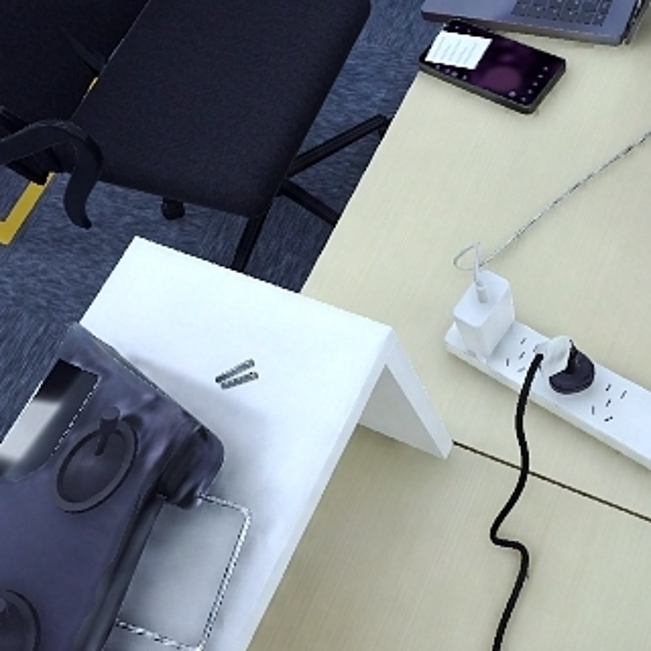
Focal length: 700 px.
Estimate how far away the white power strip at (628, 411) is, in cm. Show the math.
True size ~ 5.6 cm
Opposite edges: (610, 446), (642, 386)
Size in the image = sqrt((642 - 610)**2 + (446 - 386)**2) = 68 px
Depth = focal length * true size / size in the image = 700 * 5.6 / 68 = 57.6 cm
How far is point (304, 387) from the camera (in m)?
0.396
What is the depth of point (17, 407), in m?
1.642
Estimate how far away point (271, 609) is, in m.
0.593
